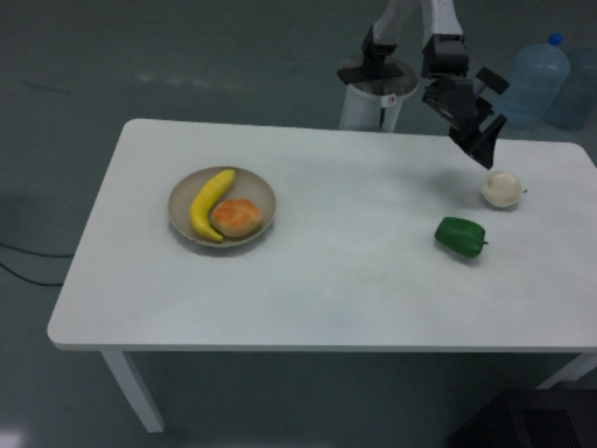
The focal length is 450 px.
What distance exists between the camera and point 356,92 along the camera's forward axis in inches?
51.48

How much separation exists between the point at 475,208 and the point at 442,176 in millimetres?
114

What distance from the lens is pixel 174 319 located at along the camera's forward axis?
785 millimetres

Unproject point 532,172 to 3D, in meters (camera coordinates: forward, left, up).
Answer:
(1.134, -0.590, 0.131)

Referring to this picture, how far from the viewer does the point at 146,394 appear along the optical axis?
1140mm

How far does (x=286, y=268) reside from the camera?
875 millimetres

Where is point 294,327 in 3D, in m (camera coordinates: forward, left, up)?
(0.795, 0.007, -0.183)

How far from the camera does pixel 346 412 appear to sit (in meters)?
1.444

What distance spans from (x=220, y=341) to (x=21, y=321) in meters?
1.140

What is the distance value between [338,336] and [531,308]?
386 mm

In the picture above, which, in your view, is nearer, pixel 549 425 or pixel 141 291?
pixel 141 291

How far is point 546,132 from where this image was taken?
255.7 cm

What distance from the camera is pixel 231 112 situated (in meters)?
2.417

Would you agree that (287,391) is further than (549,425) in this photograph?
Yes

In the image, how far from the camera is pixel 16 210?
1857 mm

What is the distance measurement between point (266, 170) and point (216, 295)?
351 millimetres

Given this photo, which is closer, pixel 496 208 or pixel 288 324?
pixel 288 324

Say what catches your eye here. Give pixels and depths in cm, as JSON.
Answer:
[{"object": "orange bread roll", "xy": [236, 223], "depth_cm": 88.1}, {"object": "water bottle", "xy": [531, 98], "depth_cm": 238.2}, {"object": "green bell pepper", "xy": [472, 242], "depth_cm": 88.9}, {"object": "yellow banana", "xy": [225, 176], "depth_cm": 96.8}]
